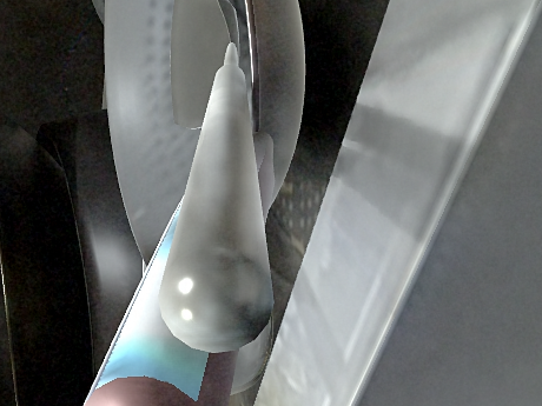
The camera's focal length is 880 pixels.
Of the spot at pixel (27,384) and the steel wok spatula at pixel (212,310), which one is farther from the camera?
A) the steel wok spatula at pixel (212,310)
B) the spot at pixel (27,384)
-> B
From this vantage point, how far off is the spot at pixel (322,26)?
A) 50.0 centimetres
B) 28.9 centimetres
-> A
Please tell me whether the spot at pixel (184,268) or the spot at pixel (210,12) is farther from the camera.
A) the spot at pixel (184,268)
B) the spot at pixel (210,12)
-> B
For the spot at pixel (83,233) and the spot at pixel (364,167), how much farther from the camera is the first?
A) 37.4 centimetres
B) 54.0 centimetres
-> A
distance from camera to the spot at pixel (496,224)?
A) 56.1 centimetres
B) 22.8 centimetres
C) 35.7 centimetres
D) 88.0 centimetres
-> C
